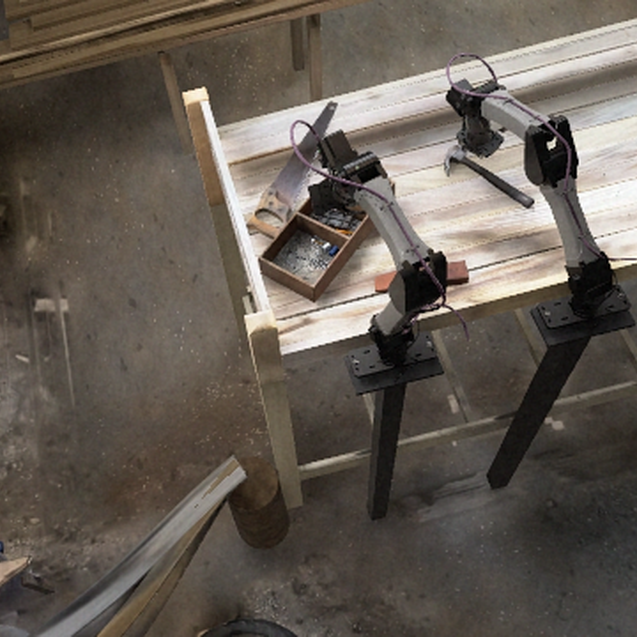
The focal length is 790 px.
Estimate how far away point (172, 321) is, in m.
3.436
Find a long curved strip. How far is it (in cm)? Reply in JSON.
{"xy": [147, 572], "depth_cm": 246.6}
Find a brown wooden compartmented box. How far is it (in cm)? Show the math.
Location: (294, 230)
Opposite edges: (287, 223), (343, 266)
Size in pixels = sqrt((343 - 287)**2 + (266 - 223)**2) = 71 px
True size ~ 18.4 cm
Depth = focal length * true size / size in pixels = 790 * 18.4 / 71 = 204.7 cm
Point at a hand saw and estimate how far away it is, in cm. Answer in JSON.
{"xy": [276, 197], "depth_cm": 214.9}
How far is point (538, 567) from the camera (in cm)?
273.3
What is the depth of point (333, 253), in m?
2.028
